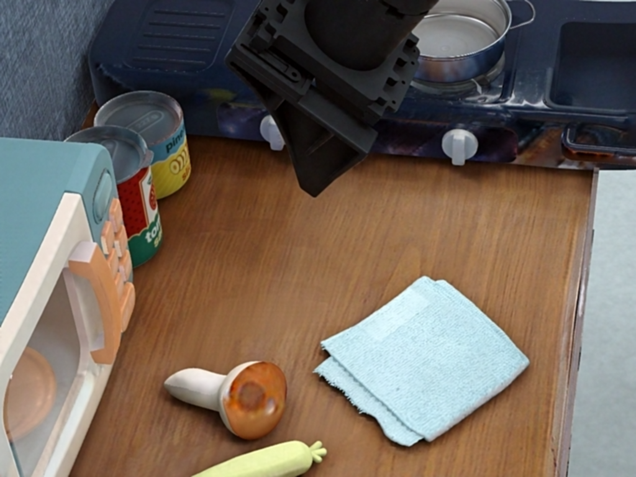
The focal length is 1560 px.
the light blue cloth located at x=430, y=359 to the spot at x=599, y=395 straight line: 0.906m
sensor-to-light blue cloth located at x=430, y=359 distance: 1.028m
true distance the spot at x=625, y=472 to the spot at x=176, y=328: 0.880m
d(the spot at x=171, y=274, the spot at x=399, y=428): 0.221m
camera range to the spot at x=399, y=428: 0.993m
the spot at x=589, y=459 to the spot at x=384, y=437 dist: 0.876m
